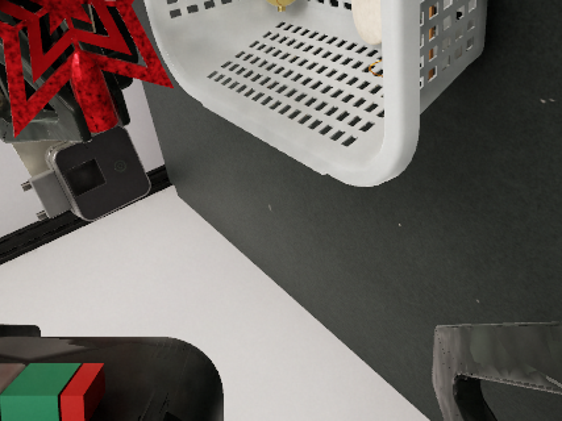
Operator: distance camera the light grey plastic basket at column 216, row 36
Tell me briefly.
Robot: Maybe 45.7 cm.
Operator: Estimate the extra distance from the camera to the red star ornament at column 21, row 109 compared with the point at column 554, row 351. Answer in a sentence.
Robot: It's 11.0 cm farther away.
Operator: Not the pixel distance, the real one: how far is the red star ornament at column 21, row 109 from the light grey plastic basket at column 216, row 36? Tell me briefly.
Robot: Roughly 28.7 cm.
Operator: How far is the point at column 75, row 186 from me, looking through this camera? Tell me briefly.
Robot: Estimated at 30.0 cm.
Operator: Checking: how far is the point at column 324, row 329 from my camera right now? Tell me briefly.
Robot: 71.3 cm.
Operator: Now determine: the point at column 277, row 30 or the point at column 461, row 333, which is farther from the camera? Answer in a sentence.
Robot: The farther one is the point at column 277, row 30.
